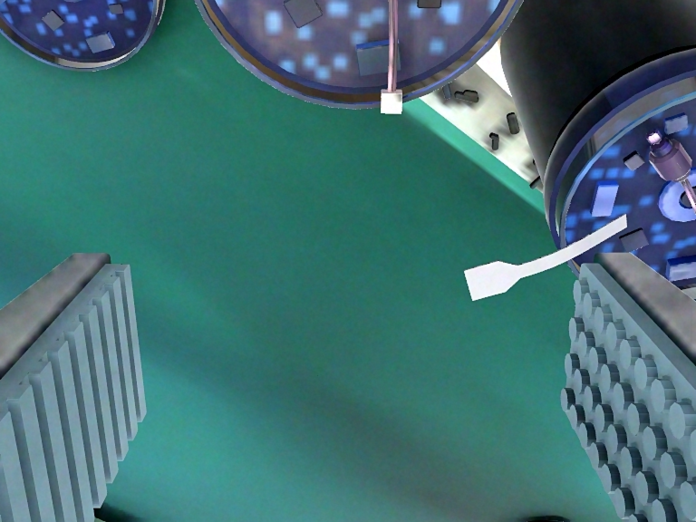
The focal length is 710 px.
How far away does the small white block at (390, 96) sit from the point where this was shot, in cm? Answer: 13.9 centimeters
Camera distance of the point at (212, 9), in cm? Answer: 13.7 centimeters
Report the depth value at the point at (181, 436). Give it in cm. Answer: 45.4 centimeters
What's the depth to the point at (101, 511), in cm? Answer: 51.5 centimeters
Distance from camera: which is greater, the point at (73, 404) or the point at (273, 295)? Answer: the point at (273, 295)
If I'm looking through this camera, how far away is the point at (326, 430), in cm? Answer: 44.9 centimeters
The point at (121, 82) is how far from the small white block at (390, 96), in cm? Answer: 18.9 centimeters
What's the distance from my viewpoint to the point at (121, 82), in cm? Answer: 29.3 centimeters
